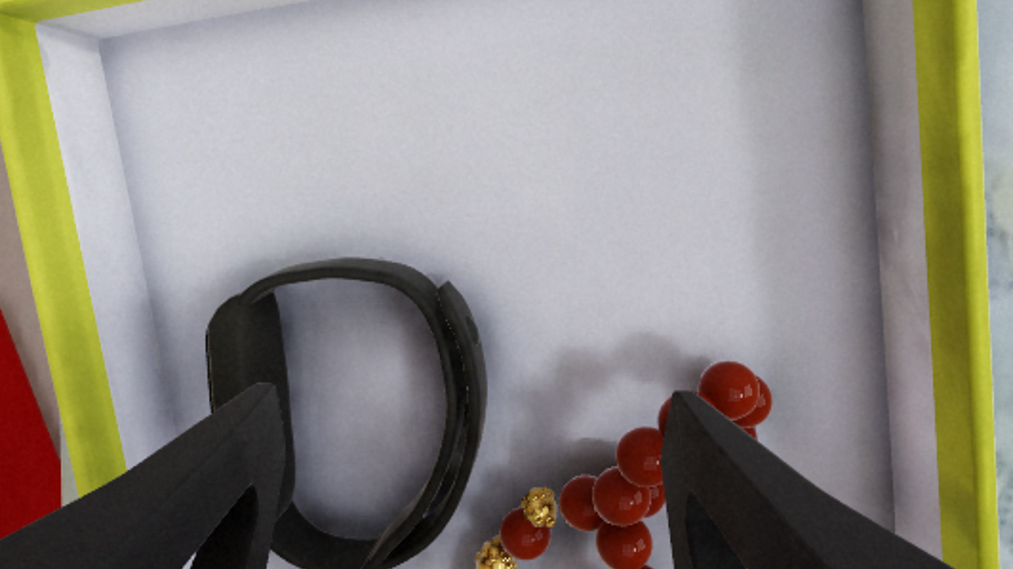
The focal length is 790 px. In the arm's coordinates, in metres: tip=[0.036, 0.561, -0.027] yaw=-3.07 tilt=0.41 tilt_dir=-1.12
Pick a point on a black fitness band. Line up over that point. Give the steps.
Black fitness band: pixel (242, 322)
Where the gripper would land: (513, 340)
Gap right in the image ≈ -0.052 m
Gap up in the image ≈ 0.005 m
Image right, in the arm's axes = (cos(yaw), sin(yaw)) = (cos(-3.07), sin(-3.07)) = (-0.997, -0.072)
Image up, in the arm's axes = (-sin(yaw), cos(yaw)) = (0.072, -0.997)
Move = gap right × image right + gap up × image up = -0.052 × (-0.997, -0.072) + 0.005 × (0.072, -0.997) = (0.052, -0.001) m
Target = tip + move = (0.036, 0.561) + (0.052, -0.001) = (0.088, 0.560) m
Distance to move = √(0.052² + (-0.001)²) = 0.052 m
Lined up before moving (within 0.02 m)? 0.052 ≥ 0.02, so no
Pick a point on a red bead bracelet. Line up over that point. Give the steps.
Red bead bracelet: pixel (627, 507)
Where the gripper would land: (513, 340)
Gap right in the image ≈ 0.023 m
Gap up in the image ≈ -0.023 m
Image right, in the arm's axes = (cos(yaw), sin(yaw)) = (cos(-3.07), sin(-3.07)) = (-0.997, -0.072)
Image up, in the arm's axes = (-sin(yaw), cos(yaw)) = (0.072, -0.997)
Move = gap right × image right + gap up × image up = 0.023 × (-0.997, -0.072) + (-0.023) × (0.072, -0.997) = (-0.025, 0.021) m
Target = tip + move = (0.036, 0.561) + (-0.025, 0.021) = (0.011, 0.582) m
Distance to move = √((-0.025)² + 0.021²) = 0.033 m
Lined up before moving (within 0.02 m)? 0.033 ≥ 0.02, so no
